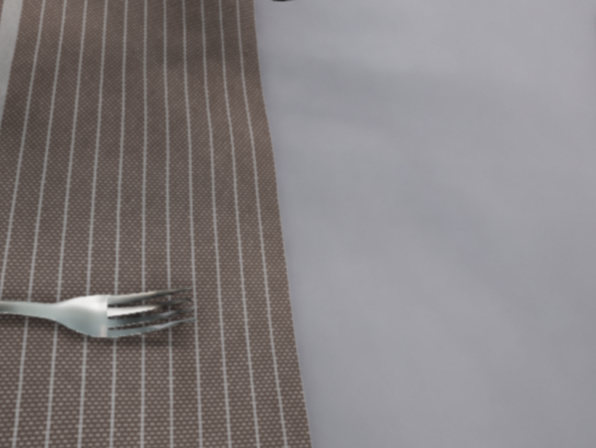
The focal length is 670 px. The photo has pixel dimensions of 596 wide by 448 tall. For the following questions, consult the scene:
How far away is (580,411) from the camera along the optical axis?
359mm

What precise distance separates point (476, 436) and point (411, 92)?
0.24m

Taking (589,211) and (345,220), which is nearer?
(345,220)

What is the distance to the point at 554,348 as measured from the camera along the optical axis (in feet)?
1.24

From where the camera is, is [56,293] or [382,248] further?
[382,248]

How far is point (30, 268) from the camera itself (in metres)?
0.33

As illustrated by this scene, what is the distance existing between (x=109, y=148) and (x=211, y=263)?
0.09m

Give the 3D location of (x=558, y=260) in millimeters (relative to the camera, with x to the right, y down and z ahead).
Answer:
(163, 23, 417)

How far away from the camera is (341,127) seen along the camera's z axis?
1.449 feet

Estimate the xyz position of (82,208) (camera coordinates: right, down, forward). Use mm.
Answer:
(-113, -8, 360)

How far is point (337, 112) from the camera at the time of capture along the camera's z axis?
1.473ft

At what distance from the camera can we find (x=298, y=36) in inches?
19.09

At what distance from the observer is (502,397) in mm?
353

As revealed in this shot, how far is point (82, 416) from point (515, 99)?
373 millimetres

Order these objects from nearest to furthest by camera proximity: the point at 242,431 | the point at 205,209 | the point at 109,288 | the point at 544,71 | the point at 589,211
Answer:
the point at 242,431
the point at 109,288
the point at 205,209
the point at 589,211
the point at 544,71

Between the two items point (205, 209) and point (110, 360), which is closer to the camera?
point (110, 360)

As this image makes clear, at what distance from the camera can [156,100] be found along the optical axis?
416 millimetres

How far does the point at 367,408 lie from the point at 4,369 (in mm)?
169

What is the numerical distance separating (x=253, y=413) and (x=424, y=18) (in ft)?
1.17

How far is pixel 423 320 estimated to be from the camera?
370mm

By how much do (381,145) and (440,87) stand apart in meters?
0.08

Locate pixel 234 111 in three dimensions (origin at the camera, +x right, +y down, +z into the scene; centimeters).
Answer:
(-4.0, -7.1, 42.5)

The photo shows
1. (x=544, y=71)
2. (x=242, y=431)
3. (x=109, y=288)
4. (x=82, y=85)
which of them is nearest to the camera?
(x=242, y=431)
